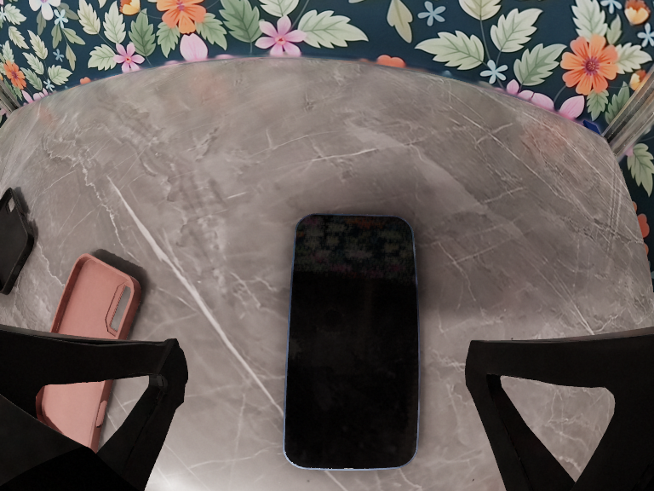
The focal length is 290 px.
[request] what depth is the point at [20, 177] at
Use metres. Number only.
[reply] 0.223
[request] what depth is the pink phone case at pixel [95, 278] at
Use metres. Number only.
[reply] 0.167
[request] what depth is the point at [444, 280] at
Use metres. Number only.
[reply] 0.167
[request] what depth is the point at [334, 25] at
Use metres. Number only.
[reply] 0.254
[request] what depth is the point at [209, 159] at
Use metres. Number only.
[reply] 0.208
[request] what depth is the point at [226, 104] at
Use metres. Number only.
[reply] 0.237
